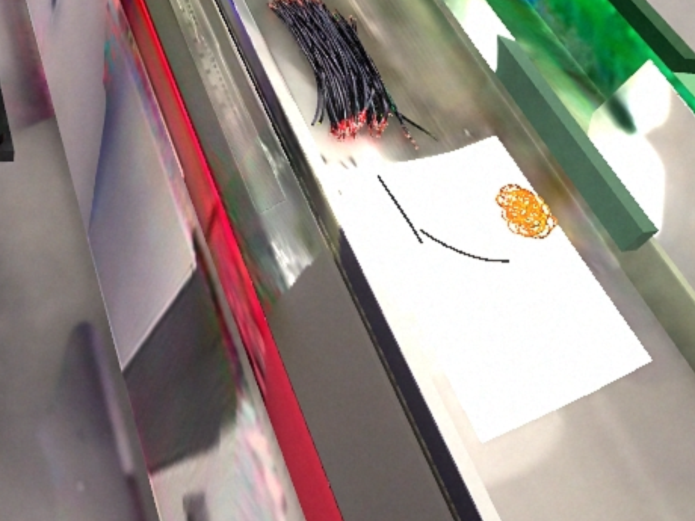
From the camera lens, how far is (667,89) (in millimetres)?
692

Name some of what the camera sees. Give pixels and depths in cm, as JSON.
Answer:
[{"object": "white paper sheet", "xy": [522, 313], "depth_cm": 66.4}, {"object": "industrial machine", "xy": [204, 422], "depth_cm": 77.9}]

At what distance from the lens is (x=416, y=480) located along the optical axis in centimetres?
51.5

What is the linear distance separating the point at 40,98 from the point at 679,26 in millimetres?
1528

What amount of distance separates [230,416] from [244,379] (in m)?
0.056

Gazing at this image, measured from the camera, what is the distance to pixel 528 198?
29.44 inches

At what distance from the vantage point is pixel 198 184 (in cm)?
70.7

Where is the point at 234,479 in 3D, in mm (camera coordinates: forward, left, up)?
(721, 119, -232)

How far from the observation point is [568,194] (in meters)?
0.756

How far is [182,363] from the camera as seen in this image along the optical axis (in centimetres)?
82.7

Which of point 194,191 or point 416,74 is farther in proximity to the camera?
point 416,74

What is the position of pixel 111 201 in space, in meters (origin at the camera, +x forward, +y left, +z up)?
(1.029, 0.356, 0.089)

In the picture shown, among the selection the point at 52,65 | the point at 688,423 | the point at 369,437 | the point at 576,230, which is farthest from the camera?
the point at 52,65

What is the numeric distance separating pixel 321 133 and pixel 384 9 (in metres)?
0.272

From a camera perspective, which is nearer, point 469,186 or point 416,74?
point 469,186

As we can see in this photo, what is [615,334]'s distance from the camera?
66.7 centimetres

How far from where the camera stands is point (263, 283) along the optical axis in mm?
620

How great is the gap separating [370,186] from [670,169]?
0.295 m
